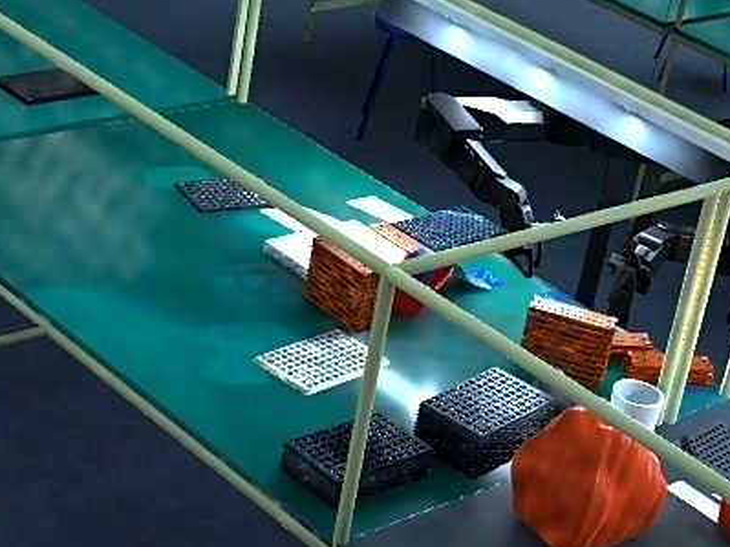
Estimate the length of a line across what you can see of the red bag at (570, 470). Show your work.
Physical span ≈ 29.1 cm
Edges: (532, 436), (639, 534)
Span in pixels = √((639 - 532)² + (534 - 436)²) = 145 px
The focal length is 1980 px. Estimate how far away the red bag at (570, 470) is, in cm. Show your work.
Distance = focal length · physical span / span in pixels = 1980 · 29.1 / 145 = 397.4 cm
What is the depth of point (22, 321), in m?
5.805
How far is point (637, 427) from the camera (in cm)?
308.9
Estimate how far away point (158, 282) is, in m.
4.529
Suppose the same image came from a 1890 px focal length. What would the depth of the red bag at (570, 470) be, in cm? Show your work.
Distance = focal length · physical span / span in pixels = 1890 · 29.1 / 145 = 379.3 cm
